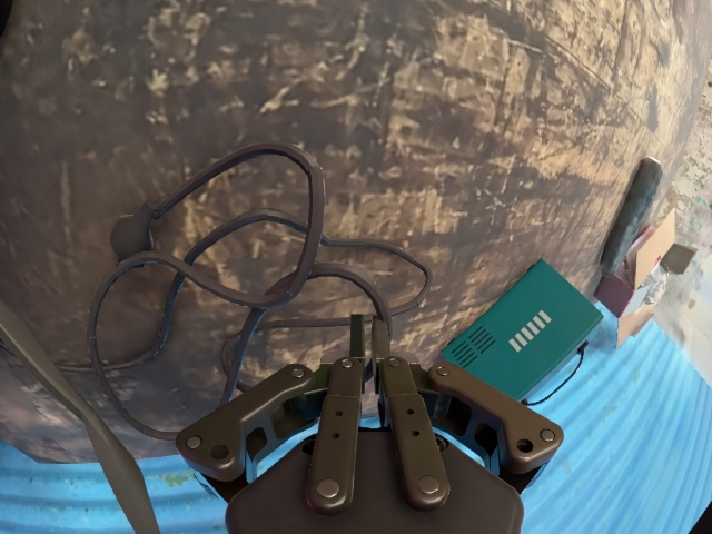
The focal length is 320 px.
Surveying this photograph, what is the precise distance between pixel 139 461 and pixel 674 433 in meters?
1.512

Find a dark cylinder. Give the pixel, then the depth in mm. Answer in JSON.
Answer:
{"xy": [646, 181], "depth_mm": 456}

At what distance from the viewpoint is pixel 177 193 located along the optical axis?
16.0 cm

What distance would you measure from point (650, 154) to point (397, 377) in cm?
82.3

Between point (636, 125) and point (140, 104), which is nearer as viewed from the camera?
point (140, 104)

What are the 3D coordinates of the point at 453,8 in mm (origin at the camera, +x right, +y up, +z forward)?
(73, 193, 174)

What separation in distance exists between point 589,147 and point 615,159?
0.140 meters

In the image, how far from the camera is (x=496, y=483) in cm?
7.0

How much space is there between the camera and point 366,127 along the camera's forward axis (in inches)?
8.46

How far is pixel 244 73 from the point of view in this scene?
0.158m

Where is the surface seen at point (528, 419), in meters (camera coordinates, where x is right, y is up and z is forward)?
(0.058, -0.052, 0.088)

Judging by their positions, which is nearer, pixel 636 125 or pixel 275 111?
pixel 275 111

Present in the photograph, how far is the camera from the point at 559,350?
0.378 metres

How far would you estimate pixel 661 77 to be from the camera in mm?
334

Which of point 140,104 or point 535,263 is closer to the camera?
point 140,104

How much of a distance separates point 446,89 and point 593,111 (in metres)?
0.273

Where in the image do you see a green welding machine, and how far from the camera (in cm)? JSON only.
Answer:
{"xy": [515, 334], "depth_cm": 42.8}

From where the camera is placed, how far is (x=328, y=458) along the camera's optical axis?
7.5cm

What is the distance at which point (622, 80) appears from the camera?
29.5 centimetres
